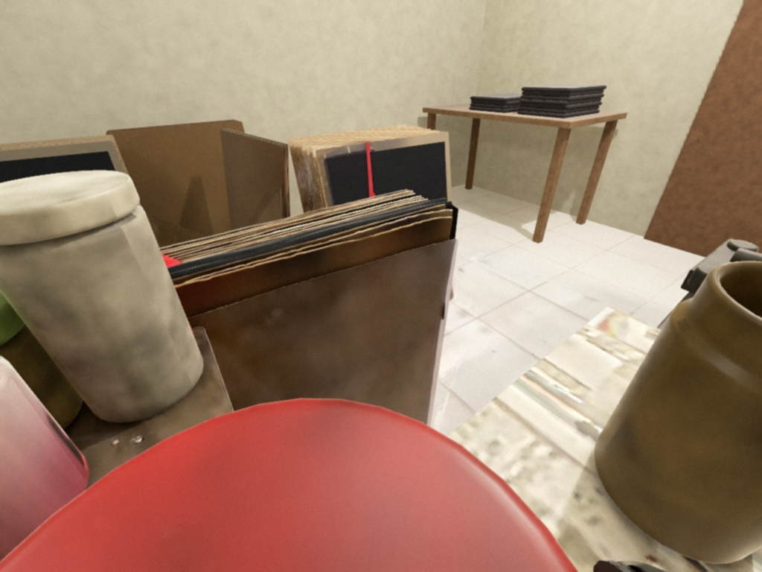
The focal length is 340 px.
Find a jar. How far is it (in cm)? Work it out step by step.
Pixel: (104, 303)
Opposite edges: (42, 175), (138, 420)
Size in pixels = sqrt((138 - 42)**2 + (420 - 175)**2) = 263 px
True size ~ 21.1 cm
Depth = focal length * true size / size in pixels = 340 * 21.1 / 263 = 27.3 cm
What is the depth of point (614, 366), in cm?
30.9
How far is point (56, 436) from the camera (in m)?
0.24
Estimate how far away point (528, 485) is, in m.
0.22
